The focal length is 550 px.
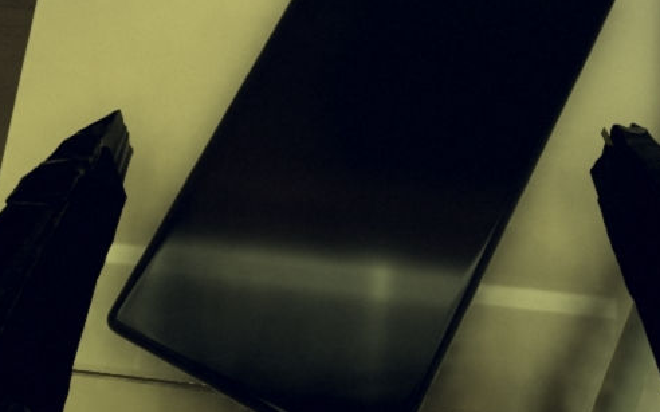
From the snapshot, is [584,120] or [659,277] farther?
[584,120]

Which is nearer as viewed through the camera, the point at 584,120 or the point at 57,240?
the point at 57,240

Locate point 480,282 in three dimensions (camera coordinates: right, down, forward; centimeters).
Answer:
(3.6, 1.8, 13.4)

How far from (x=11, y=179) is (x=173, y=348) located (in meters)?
0.063

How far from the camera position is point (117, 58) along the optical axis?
0.148 m

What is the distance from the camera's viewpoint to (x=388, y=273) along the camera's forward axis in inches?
5.17

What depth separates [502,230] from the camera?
134 mm

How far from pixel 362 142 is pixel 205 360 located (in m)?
0.064

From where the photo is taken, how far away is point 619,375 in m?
0.120

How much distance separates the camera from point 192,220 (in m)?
0.133

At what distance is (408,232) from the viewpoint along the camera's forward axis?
0.133m

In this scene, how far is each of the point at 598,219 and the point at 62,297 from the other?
0.408 ft

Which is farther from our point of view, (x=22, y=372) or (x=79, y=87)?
(x=79, y=87)

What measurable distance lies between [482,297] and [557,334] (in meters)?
0.020

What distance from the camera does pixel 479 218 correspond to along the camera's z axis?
0.439 ft

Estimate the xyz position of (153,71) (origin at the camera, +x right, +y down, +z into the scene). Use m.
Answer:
(-0.048, -0.036, 0.148)

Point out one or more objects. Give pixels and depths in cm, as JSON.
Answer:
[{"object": "black smartphone", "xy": [404, 50], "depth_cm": 14.1}]

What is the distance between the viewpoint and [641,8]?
0.152 meters
